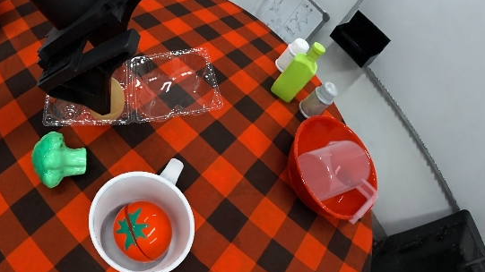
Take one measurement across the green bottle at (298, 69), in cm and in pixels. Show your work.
Physical size ≈ 4.3 cm
Endpoints: (289, 62), (310, 79)
Size in the image = √((310 − 289)² + (79 − 62)²) = 27 px
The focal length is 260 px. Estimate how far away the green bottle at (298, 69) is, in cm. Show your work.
Depth = focal length × physical size ÷ size in the image = 260 × 4.3 ÷ 27 = 41.4 cm
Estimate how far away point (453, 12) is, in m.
0.693
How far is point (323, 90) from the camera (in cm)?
41.4
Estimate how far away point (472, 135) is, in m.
0.767
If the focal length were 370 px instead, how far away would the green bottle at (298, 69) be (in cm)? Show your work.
Depth = focal length × physical size ÷ size in the image = 370 × 4.3 ÷ 27 = 58.9 cm
